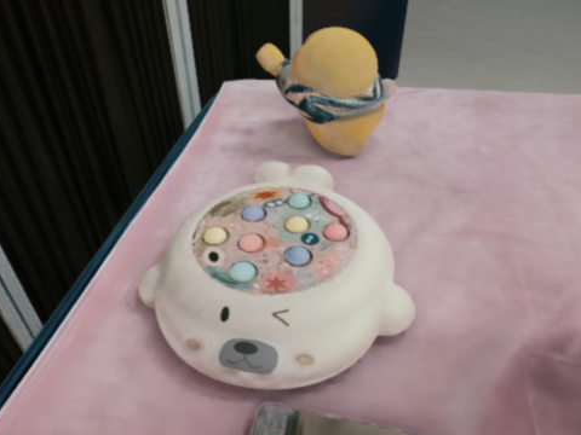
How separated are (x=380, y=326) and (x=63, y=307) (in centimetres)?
27.7

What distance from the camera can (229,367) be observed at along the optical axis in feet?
1.060

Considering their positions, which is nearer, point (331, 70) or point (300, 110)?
point (331, 70)

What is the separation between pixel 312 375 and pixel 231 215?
6.52 inches

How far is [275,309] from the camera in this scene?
1.104 feet

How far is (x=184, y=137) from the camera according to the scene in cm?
65.2

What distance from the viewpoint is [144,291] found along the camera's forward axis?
15.28 inches

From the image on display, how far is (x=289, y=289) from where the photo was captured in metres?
0.349

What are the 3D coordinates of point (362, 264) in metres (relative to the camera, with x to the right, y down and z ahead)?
(0.059, 0.038, 0.372)

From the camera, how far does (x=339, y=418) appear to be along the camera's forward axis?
30.4cm

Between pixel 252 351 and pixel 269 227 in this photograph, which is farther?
pixel 269 227

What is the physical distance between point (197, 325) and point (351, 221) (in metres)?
0.163

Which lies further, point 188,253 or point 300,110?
point 300,110

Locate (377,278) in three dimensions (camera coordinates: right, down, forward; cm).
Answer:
(7.0, 4.9, 36.9)

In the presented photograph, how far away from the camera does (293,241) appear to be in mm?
393

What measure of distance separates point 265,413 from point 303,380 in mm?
36

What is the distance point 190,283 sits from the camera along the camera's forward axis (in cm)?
36.2
